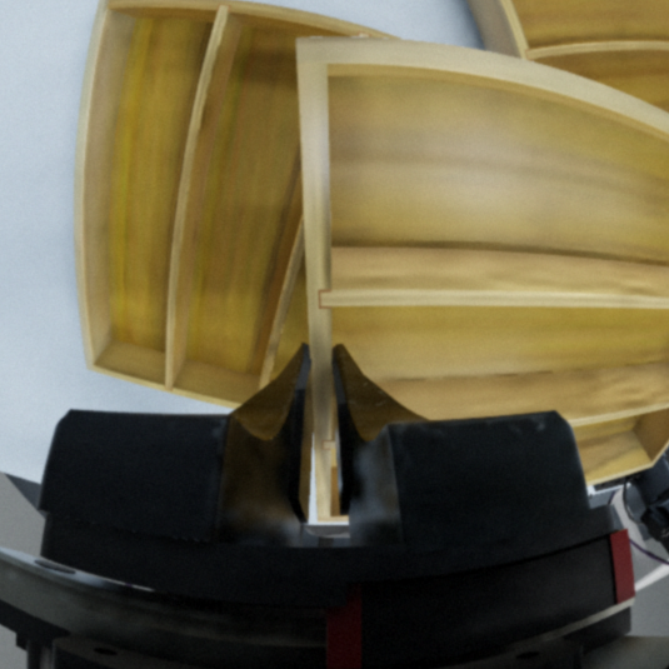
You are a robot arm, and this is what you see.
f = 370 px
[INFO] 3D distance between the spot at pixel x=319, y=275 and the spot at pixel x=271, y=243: 133mm
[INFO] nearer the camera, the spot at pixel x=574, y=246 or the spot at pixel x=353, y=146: the spot at pixel x=353, y=146
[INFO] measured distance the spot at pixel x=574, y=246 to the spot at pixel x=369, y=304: 103mm
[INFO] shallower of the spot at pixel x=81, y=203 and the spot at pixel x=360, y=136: the spot at pixel x=360, y=136
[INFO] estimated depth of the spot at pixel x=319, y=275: 103mm
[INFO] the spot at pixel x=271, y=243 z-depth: 225mm
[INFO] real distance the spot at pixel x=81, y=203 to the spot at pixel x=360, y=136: 164mm
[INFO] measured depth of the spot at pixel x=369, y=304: 109mm
